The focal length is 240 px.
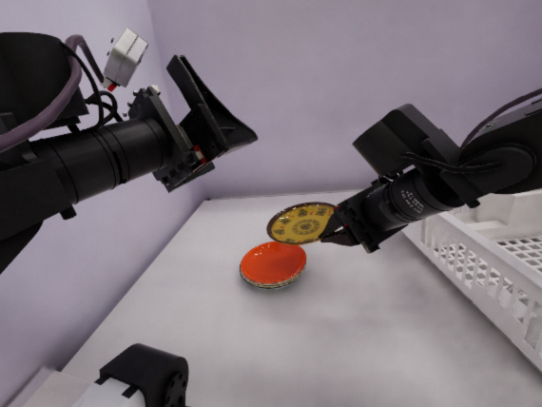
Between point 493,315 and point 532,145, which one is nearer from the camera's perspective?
point 532,145

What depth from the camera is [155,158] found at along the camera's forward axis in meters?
0.225

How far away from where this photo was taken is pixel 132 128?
0.208 metres

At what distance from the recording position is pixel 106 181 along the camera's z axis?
7.55 inches

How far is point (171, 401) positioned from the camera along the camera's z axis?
0.838 feet

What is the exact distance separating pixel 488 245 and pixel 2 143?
508 millimetres

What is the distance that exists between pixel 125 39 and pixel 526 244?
2.544ft

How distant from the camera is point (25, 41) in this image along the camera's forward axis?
13.2 centimetres

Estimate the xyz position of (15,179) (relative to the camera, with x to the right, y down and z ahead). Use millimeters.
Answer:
(-150, -15, 122)

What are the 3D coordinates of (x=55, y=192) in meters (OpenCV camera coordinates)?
(-0.144, -0.008, 0.143)

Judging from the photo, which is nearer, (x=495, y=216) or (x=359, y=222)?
(x=359, y=222)

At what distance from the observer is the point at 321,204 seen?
0.546m

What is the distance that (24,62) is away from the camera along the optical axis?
0.439ft

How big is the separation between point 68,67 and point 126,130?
6.0cm

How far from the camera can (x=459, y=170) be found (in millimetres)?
232

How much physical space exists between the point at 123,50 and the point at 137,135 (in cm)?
8.6

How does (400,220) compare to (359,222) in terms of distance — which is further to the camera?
(359,222)
